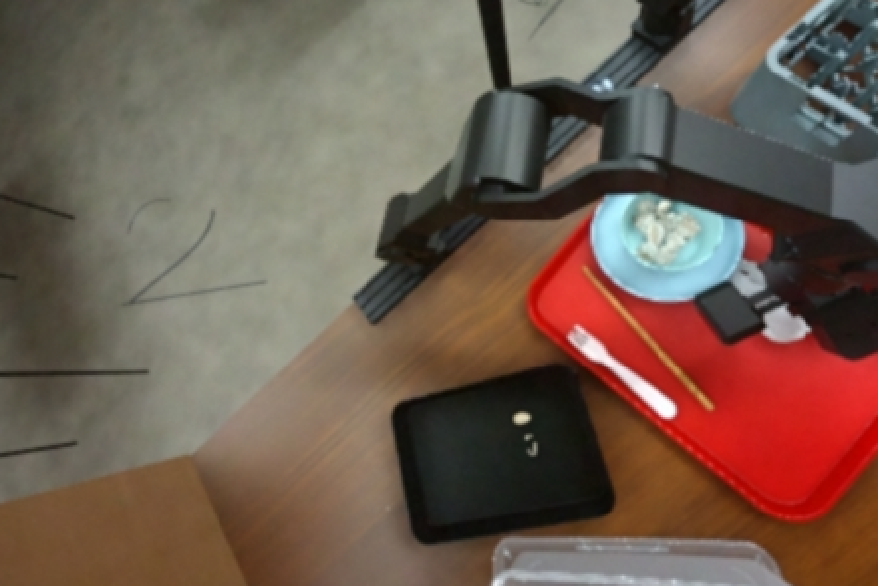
The camera sees the red tray at pixel (777, 422) at a depth of 47.7 centimetres.
The distance separating the black tray at pixel (447, 453) and the light blue bowl at pixel (700, 245) is roughly 45.3 centimetres.
The span of the black tray at pixel (447, 453) along its longest direction is 27.3 centimetres.
